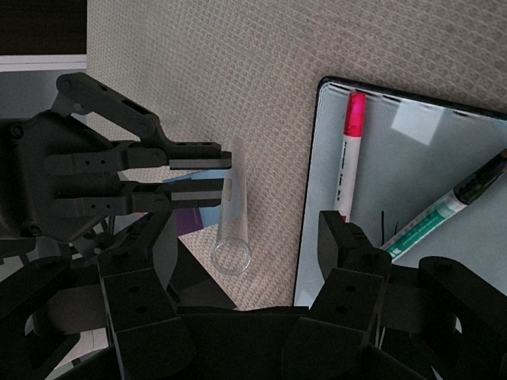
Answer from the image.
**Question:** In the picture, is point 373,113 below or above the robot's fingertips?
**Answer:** above

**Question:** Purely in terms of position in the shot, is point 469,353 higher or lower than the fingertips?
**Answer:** lower

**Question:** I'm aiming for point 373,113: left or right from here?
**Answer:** right

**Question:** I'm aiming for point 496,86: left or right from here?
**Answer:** right

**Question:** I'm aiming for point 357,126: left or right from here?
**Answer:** right

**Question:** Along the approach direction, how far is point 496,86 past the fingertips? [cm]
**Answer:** 16.1

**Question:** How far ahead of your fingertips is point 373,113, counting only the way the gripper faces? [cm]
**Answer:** 22.9

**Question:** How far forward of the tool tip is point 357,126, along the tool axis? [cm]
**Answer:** 22.7

